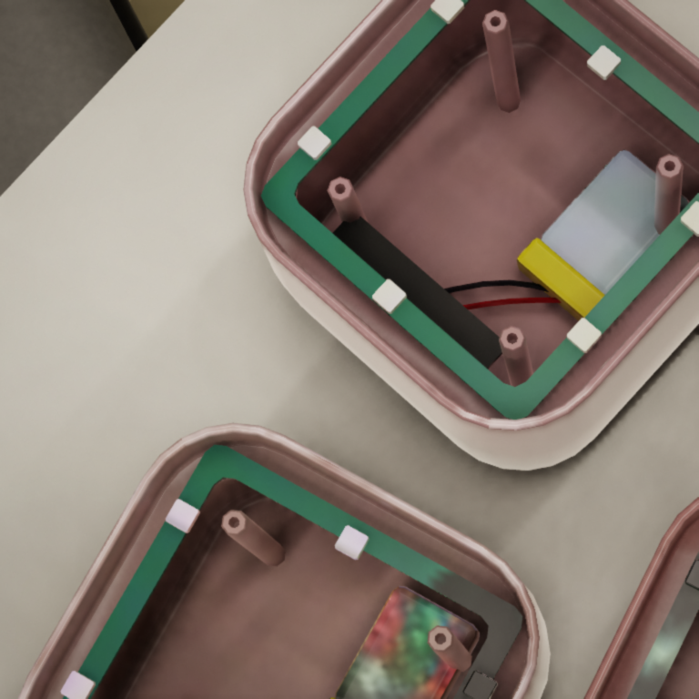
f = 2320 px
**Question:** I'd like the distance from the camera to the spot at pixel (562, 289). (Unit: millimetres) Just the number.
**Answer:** 487

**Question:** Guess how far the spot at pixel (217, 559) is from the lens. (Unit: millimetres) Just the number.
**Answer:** 491

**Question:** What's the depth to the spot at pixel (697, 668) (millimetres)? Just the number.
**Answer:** 474

